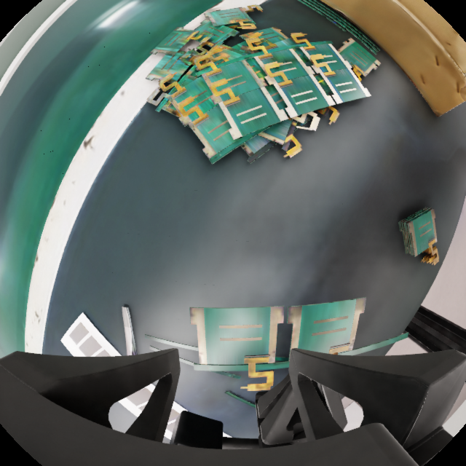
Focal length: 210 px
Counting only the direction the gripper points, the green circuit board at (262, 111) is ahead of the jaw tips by 61mm.
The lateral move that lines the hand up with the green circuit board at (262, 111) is 25mm to the right.
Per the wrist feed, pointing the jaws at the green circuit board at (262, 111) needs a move up.
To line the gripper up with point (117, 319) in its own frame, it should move 130mm to the left and 28mm down.
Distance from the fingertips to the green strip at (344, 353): 80mm.
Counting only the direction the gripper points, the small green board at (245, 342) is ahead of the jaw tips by 22mm.
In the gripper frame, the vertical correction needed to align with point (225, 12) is 334mm up.
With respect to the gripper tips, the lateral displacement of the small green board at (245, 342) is 7mm to the right.
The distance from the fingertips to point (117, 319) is 172mm.
